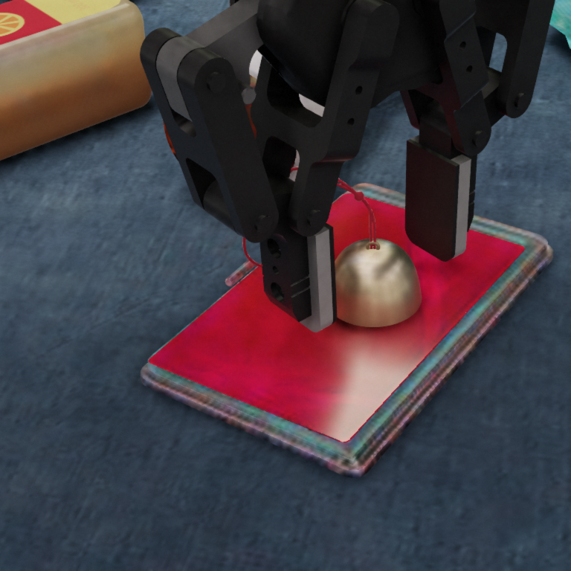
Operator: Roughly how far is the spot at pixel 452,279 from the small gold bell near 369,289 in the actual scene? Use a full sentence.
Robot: The Euclidean distance from the spot at pixel 452,279 to the small gold bell near 369,289 measures 1.6 in.
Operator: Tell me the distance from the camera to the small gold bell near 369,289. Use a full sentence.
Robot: From the lens, the small gold bell near 369,289 is about 15.0 in away.
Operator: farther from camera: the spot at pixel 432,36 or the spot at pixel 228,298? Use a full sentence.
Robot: Given the spot at pixel 432,36 and the spot at pixel 228,298, the farther one from the lens is the spot at pixel 228,298.
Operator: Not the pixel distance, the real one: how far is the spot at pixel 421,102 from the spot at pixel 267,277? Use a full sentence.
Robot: Taking depth into account, the spot at pixel 421,102 and the spot at pixel 267,277 are 2.9 in apart.
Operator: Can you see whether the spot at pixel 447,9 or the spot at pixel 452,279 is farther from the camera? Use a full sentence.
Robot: Ranking the spot at pixel 447,9 and the spot at pixel 452,279 by depth, the farther comes out as the spot at pixel 452,279.
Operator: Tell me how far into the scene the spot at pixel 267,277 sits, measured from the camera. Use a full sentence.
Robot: In camera coordinates, the spot at pixel 267,277 has a depth of 14.5 in.
